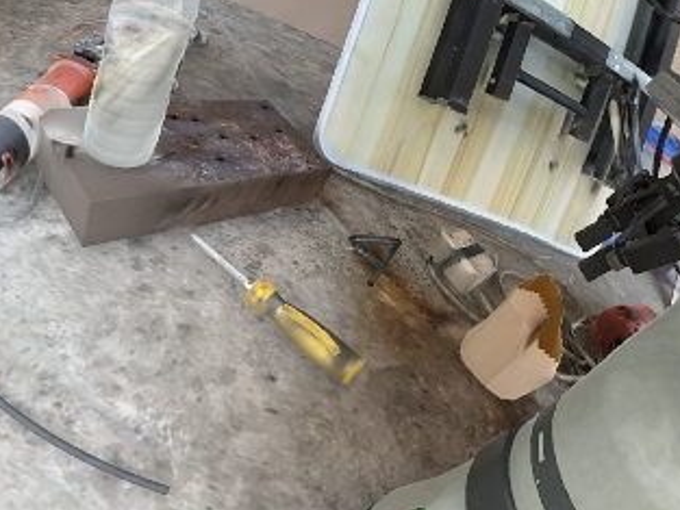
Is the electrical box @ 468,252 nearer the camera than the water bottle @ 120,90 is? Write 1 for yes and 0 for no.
0

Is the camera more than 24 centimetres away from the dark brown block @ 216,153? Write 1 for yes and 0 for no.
1

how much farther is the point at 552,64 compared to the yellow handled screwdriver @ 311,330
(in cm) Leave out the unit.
30.4

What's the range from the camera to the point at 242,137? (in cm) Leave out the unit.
57.9

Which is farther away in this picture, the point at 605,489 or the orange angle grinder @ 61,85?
orange angle grinder @ 61,85

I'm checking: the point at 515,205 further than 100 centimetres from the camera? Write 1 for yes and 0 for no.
0

